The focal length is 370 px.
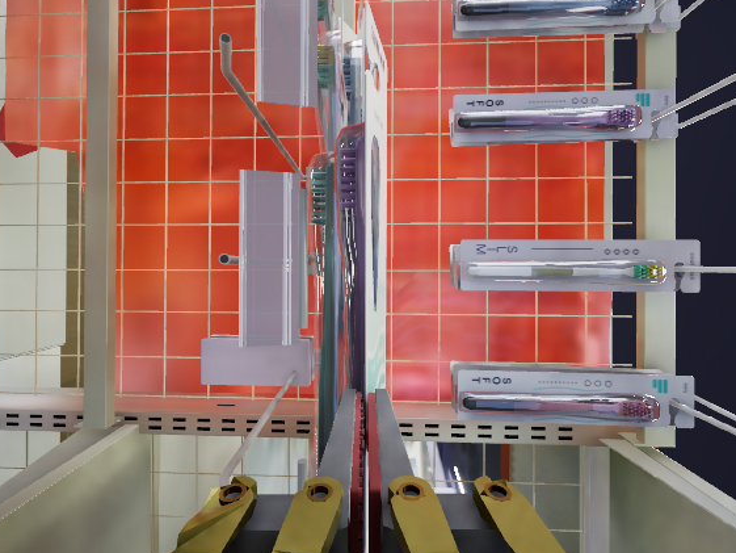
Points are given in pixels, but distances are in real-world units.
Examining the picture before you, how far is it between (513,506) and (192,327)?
557mm

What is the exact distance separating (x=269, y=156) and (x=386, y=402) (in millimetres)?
495

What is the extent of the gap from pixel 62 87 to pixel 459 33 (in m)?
0.594

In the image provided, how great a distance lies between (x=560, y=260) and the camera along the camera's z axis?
37.3cm

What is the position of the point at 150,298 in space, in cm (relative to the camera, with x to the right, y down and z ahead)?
(-32.9, 3.3, 55.6)

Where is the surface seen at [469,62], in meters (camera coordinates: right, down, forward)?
(0.149, -0.315, 0.532)

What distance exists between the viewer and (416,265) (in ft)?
1.774

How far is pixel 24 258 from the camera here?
33.44 inches

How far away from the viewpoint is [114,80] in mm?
450

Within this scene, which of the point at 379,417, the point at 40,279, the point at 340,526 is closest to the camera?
the point at 340,526

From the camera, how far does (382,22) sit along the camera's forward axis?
0.536 meters

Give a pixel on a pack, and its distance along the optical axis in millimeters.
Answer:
(500, 4), 385 millimeters

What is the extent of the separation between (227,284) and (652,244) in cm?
52.9

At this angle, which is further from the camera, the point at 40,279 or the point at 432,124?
the point at 40,279

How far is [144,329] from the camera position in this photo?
1.829 feet

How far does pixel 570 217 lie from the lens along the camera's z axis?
52.8 centimetres

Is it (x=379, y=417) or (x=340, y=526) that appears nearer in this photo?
(x=340, y=526)

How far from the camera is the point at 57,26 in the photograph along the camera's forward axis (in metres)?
0.554
